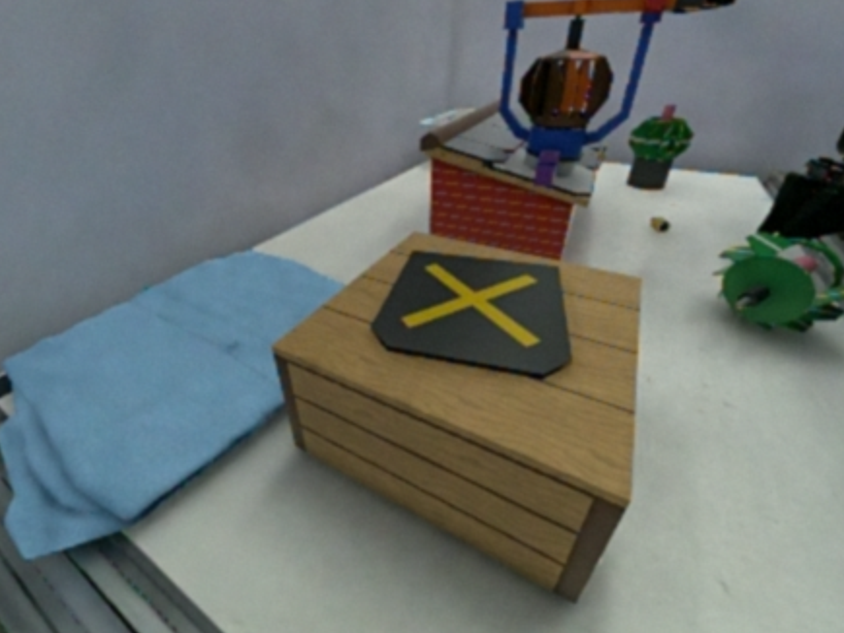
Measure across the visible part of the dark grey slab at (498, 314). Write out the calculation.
Real span ≈ 12.1 cm
Edges: (388, 296), (568, 326)
Span in pixels = √((568 − 388)² + (326 − 296)²) = 182 px
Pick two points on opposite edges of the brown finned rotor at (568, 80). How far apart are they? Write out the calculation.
Real span ≈ 9.2 cm
Edges: (542, 56), (599, 108)
Span in pixels = √((599 − 542)² + (108 − 56)²) = 77 px
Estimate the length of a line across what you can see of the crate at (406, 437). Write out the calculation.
Real span ≈ 20.0 cm
Edges: (341, 290), (632, 455)
Span in pixels = √((632 − 341)² + (455 − 290)²) = 335 px
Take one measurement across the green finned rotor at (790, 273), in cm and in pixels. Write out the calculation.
Real span ≈ 9.4 cm
Edges: (766, 330), (805, 241)
Span in pixels = √((805 − 766)² + (330 − 241)²) = 97 px
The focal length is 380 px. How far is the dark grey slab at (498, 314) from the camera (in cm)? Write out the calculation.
Distance = focal length × real span ÷ span in pixels = 380 × 12.1 ÷ 182 = 25.3 cm
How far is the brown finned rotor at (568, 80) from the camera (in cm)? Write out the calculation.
Distance = focal length × real span ÷ span in pixels = 380 × 9.2 ÷ 77 = 45.4 cm
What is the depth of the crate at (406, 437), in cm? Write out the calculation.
Distance = focal length × real span ÷ span in pixels = 380 × 20.0 ÷ 335 = 22.7 cm
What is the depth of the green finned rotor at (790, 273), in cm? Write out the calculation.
Distance = focal length × real span ÷ span in pixels = 380 × 9.4 ÷ 97 = 36.8 cm
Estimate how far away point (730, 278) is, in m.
0.392
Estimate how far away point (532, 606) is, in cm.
20.8
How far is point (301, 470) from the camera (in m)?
0.278
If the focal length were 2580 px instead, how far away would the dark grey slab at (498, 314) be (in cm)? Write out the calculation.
Distance = focal length × real span ÷ span in pixels = 2580 × 12.1 ÷ 182 = 171.5 cm
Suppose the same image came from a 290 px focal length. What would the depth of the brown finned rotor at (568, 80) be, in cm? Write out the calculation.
Distance = focal length × real span ÷ span in pixels = 290 × 9.2 ÷ 77 = 34.6 cm
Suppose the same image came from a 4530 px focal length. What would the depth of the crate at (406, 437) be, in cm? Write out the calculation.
Distance = focal length × real span ÷ span in pixels = 4530 × 20.0 ÷ 335 = 270.4 cm
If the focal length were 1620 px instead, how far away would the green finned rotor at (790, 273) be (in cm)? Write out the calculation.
Distance = focal length × real span ÷ span in pixels = 1620 × 9.4 ÷ 97 = 157.0 cm
